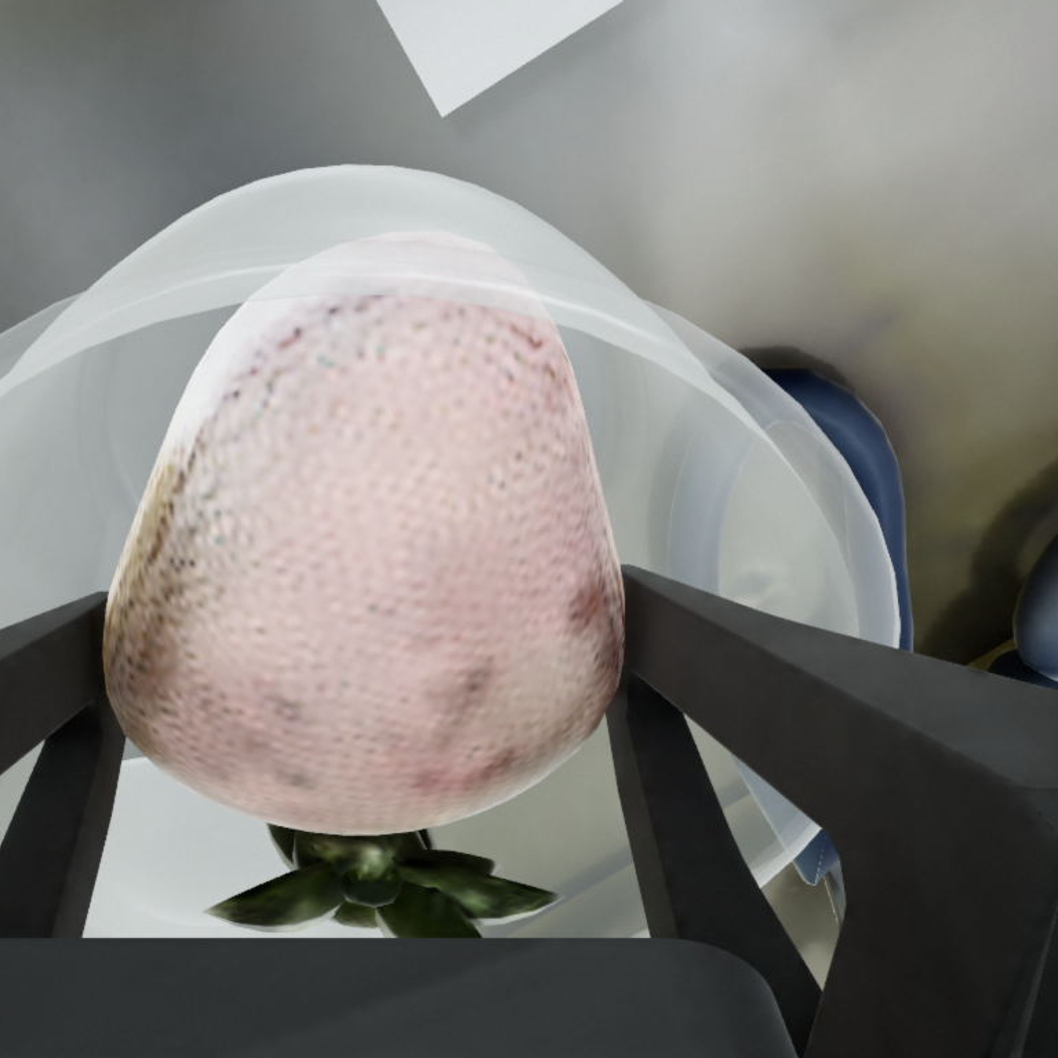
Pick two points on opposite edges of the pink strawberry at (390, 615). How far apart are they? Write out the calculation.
Actual size ≈ 5.3 cm
Opposite edges: (107, 603), (624, 626)
Size in pixels = √((624 - 107)² + (626 - 603)²) = 518 px
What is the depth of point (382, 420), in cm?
8.6
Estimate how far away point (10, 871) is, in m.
0.103
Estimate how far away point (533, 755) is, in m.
0.107
